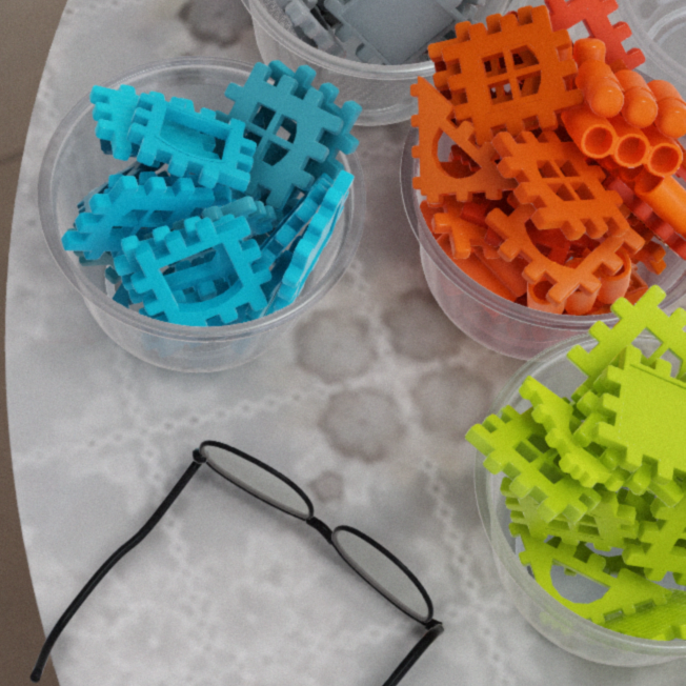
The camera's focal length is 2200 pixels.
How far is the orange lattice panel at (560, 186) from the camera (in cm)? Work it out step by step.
Actual span ≈ 5.5 cm
Endpoints: (524, 131), (595, 237)
Apparent span = √((595 - 524)² + (237 - 131)²) = 128 px
Depth = focal length · actual span / apparent span = 2200 · 5.5 / 128 = 94.5 cm
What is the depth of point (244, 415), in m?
0.99
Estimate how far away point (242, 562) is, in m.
0.96
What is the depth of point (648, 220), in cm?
93.6
